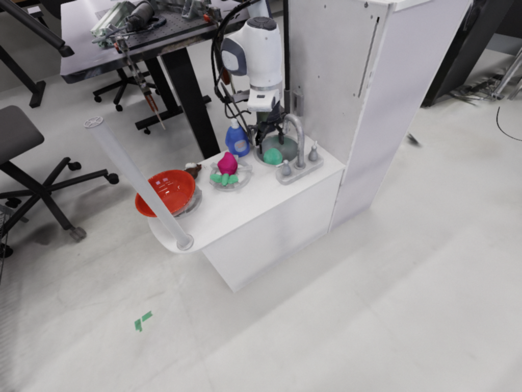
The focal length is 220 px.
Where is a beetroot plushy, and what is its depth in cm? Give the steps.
Position in the image: (227, 167)
Endpoints: (221, 183), (235, 159)
Apparent span = √((235 − 221)² + (183 − 159)²) = 28 px
Real span ≈ 8.5 cm
Distance from the camera = focal length × real span / apparent span = 220 × 8.5 / 28 = 66.8 cm
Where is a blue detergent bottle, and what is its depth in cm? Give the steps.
Position in the image: (239, 137)
Endpoints: (230, 126), (243, 156)
Apparent span = √((243 − 230)² + (156 − 126)²) = 33 px
Real span ≈ 10.8 cm
Distance from the camera = focal length × real span / apparent span = 220 × 10.8 / 33 = 72.0 cm
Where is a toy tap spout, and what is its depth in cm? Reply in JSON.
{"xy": [299, 161], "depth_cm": 64.6}
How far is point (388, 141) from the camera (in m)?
0.710
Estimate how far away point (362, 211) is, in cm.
105.5
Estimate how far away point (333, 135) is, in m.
0.663
